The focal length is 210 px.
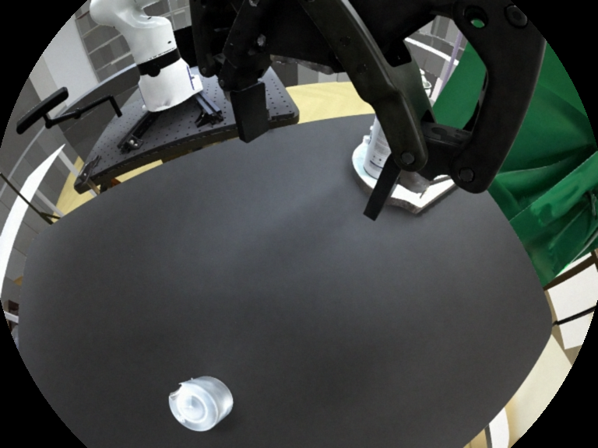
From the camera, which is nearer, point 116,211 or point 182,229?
point 182,229

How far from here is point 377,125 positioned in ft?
0.835

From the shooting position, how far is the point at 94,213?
1.057ft

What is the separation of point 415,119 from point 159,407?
0.367 meters

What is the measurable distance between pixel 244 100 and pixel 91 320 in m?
0.411

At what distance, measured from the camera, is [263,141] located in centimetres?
40.6

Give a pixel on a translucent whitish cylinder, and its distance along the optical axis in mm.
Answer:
(198,400), 141 mm

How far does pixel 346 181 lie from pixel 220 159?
24.2cm

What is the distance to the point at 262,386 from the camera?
192mm

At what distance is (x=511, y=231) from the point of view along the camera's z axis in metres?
0.291

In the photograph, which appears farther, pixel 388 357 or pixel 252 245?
pixel 252 245

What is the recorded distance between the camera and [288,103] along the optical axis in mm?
460

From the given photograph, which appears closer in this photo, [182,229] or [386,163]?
[386,163]

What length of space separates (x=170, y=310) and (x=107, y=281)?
0.507ft

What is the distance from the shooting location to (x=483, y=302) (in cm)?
22.8

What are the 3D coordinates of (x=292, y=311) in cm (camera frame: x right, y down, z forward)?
(-0.8, 10.5, 24.1)

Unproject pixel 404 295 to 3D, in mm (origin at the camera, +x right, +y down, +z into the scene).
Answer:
(139, 95, 246)

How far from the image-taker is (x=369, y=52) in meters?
0.040
